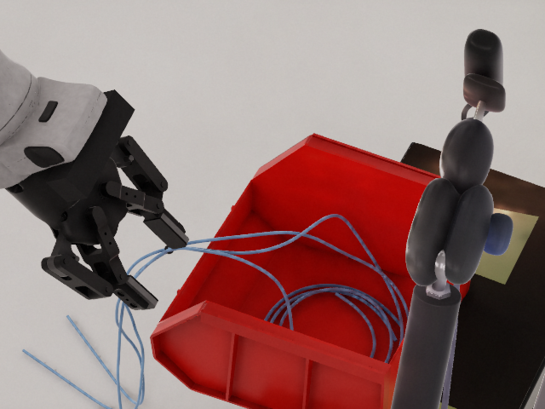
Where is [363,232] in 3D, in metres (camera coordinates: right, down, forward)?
(0.084, 0.026, 2.149)

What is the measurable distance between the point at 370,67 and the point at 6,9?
1.447 feet

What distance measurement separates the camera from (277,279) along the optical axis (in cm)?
216.6

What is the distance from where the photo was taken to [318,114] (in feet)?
8.822

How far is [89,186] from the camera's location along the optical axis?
180.2cm

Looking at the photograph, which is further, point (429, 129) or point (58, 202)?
point (429, 129)

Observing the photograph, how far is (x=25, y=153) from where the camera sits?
1.802 metres

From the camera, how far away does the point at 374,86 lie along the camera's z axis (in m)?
2.717

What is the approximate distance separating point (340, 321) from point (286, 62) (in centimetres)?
66.3

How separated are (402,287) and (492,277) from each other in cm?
8.6

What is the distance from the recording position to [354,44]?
275.7 centimetres

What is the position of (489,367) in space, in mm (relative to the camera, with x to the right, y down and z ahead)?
(196, 148, 2107)

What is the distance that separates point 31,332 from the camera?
2.492m

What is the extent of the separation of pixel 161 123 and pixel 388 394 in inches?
30.44

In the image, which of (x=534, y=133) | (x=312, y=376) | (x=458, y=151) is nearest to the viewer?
(x=458, y=151)

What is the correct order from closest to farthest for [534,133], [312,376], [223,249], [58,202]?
1. [58,202]
2. [312,376]
3. [223,249]
4. [534,133]

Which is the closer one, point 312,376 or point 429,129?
point 312,376

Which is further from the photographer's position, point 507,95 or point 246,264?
point 507,95

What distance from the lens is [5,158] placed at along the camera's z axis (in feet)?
5.945

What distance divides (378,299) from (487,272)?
0.358 ft

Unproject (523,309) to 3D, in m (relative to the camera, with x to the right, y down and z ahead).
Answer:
(0.232, 0.097, 2.151)

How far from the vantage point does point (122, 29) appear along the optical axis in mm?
2765

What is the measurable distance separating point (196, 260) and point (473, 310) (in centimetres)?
48.9
